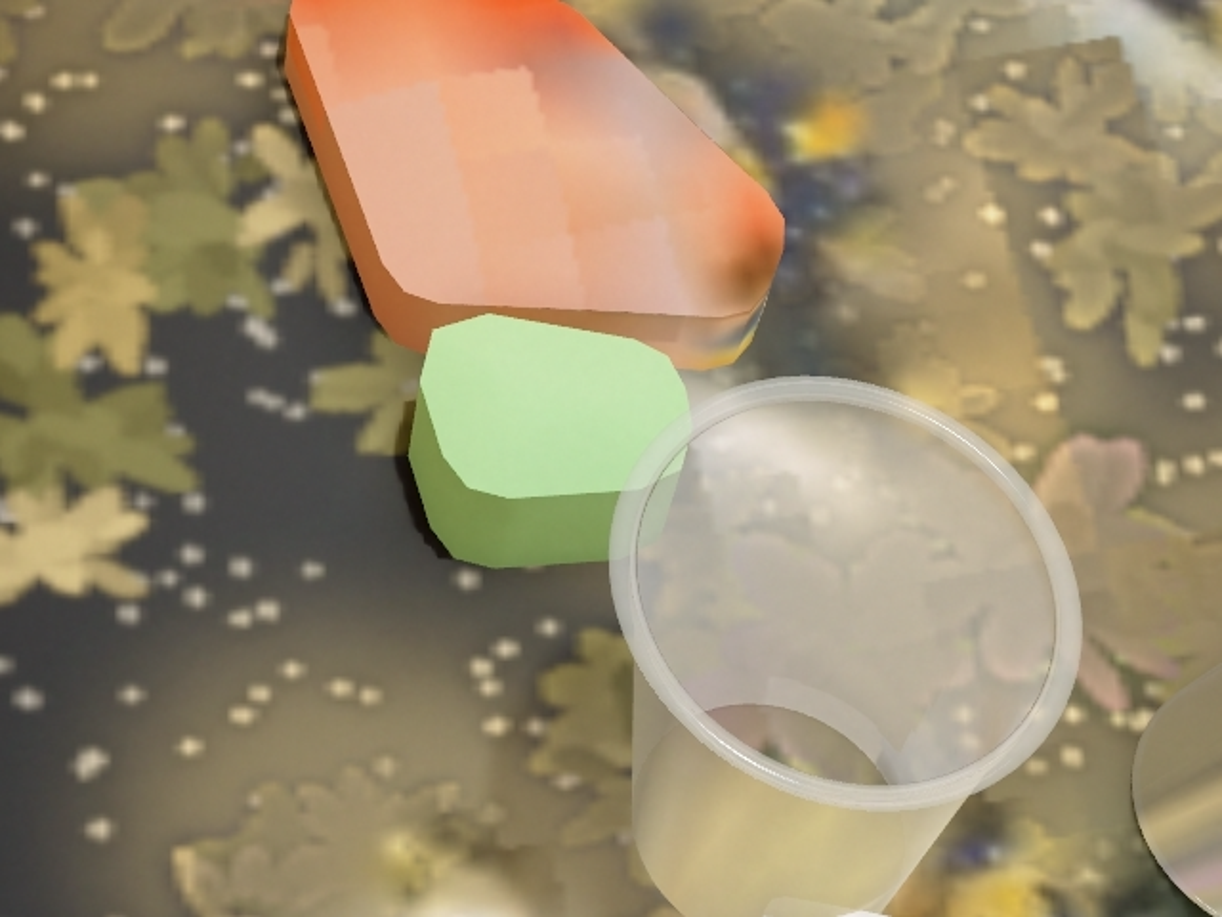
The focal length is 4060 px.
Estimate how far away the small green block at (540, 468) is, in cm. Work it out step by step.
Actual span ~ 4.2 cm
Edge pixels: (524, 565), (566, 327)
Apparent span = sqrt((566 - 524)**2 + (565 - 327)**2) = 242 px
Depth = focal length * actual span / apparent span = 4060 * 4.2 / 242 = 70.5 cm
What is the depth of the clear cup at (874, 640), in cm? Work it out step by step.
Actual span ~ 6.5 cm
Edge pixels: (634, 663), (1082, 622)
Apparent span = sqrt((1082 - 634)**2 + (663 - 622)**2) = 450 px
Depth = focal length * actual span / apparent span = 4060 * 6.5 / 450 = 58.6 cm
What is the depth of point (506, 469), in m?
0.649
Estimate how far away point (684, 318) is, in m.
0.677
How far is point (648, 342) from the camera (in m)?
0.686
